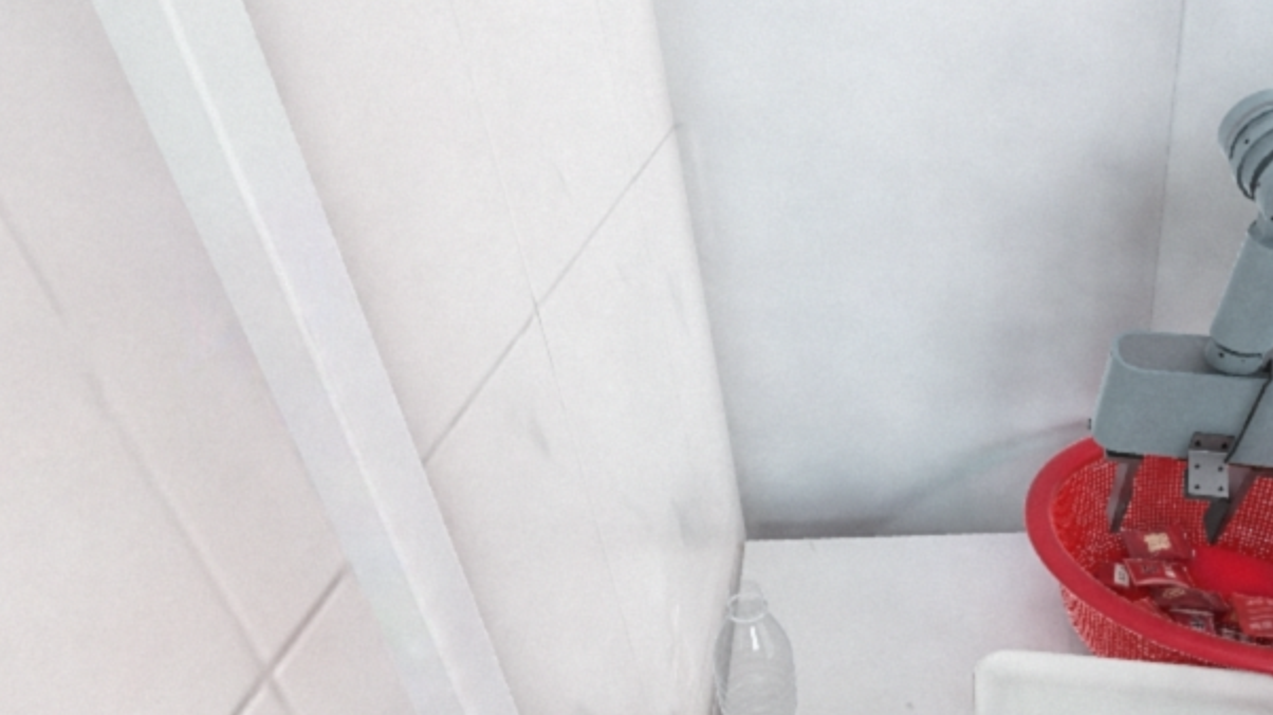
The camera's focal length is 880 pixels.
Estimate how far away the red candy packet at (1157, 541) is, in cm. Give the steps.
True size ≈ 6.4 cm
Endpoints: (1123, 541), (1187, 541)
Size in pixels = 1187 − 1123 = 64 px
Depth = focal length × true size ÷ size in pixels = 880 × 6.4 ÷ 64 = 88.0 cm
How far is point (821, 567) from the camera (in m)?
0.955
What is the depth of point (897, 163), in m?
0.821
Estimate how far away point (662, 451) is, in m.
0.700
